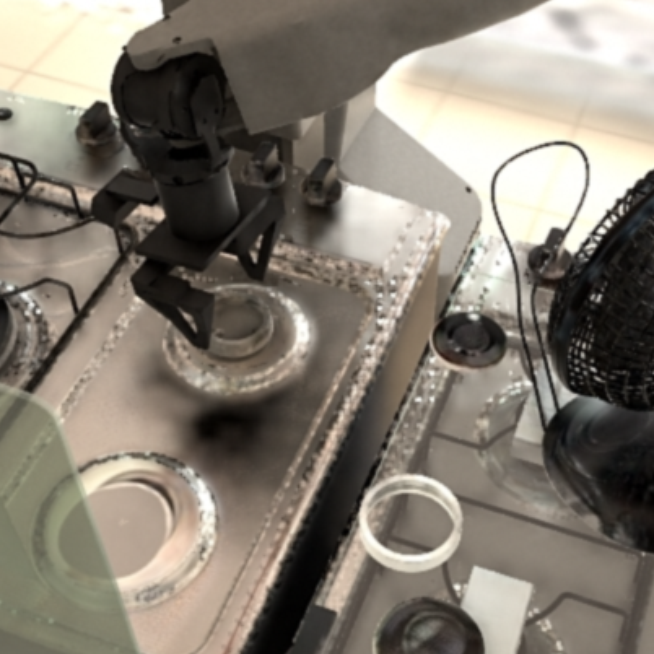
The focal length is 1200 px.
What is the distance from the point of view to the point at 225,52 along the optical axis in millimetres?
828

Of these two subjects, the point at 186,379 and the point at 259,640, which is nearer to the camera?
the point at 259,640

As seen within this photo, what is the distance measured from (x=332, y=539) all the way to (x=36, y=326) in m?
0.325

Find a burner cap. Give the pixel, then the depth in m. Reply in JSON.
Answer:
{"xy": [428, 636], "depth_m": 0.799}

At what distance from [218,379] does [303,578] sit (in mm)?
182

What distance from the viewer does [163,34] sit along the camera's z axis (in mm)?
840

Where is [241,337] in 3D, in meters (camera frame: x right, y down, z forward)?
(-0.074, 0.009, 1.045)

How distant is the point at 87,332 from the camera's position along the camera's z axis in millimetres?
1052

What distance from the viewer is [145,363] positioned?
1.036 meters

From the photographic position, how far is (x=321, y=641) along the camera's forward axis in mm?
803

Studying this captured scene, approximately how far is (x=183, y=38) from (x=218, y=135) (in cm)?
10.5

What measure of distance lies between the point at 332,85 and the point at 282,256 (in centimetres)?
27.3

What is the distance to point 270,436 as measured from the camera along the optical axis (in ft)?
3.226

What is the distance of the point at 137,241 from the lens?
1.132 m

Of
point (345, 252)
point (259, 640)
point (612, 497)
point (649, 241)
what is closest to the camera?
point (649, 241)

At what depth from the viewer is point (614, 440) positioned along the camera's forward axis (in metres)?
0.886

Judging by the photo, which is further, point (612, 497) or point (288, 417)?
point (288, 417)

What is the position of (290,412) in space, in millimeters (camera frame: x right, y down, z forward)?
(-30, 71, 1000)
